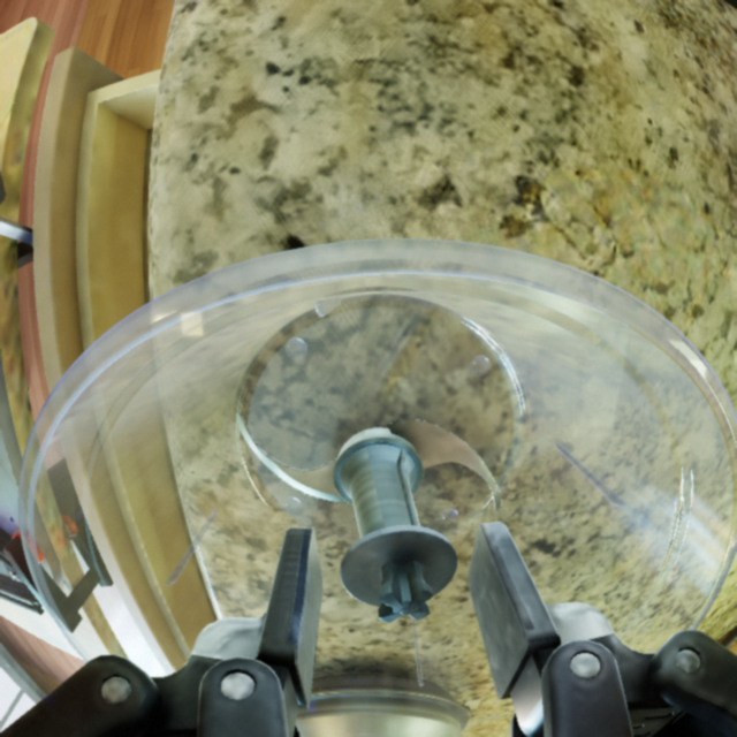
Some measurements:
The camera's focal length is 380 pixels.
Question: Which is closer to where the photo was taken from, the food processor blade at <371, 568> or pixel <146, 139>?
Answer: I'd say the food processor blade at <371, 568>.

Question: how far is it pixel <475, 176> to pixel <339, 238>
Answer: Roughly 5.5 centimetres.

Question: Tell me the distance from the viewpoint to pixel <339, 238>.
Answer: Roughly 13.0 centimetres.

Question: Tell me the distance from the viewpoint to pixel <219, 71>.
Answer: Close to 11.1 centimetres.

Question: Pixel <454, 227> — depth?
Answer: I'd say 12.8 centimetres.

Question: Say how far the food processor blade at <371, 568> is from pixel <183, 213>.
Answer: ~13.5 centimetres

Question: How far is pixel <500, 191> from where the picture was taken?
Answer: Around 12.5 centimetres.

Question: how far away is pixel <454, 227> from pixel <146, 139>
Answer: They're about 26.9 centimetres apart.

